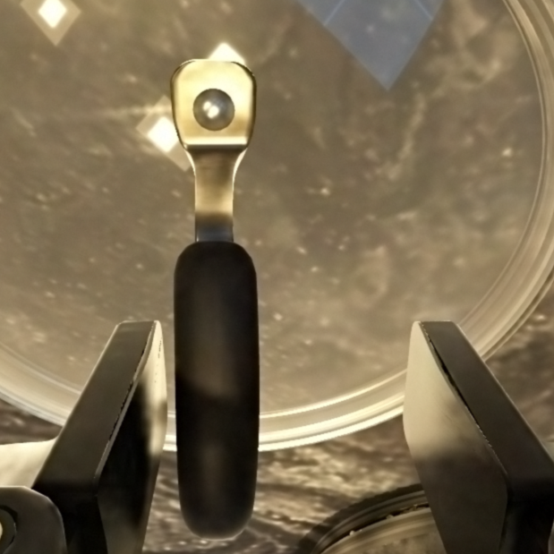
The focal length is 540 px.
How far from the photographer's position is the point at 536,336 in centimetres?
17.3

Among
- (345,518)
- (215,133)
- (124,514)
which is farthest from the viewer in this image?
(345,518)

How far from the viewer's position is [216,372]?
7.3cm

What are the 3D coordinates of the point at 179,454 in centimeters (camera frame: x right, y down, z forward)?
(-1.4, 2.5, 7.8)

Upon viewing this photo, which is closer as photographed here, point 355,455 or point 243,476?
point 243,476

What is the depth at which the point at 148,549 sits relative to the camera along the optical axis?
25.6cm

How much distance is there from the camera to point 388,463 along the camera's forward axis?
217 mm

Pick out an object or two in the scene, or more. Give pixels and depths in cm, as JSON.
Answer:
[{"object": "glass lid", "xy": [110, 13], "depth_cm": 8.4}]

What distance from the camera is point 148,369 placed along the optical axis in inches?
2.92

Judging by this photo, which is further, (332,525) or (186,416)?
(332,525)

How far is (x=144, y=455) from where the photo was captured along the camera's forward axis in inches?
2.72

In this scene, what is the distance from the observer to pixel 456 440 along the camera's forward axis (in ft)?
0.224

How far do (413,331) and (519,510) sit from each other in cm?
3.6

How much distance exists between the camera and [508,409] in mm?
66

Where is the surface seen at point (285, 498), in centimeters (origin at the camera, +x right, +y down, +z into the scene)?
(0.3, 9.1, 23.1)

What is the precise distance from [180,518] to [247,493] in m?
0.176

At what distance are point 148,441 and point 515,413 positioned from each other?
45 mm
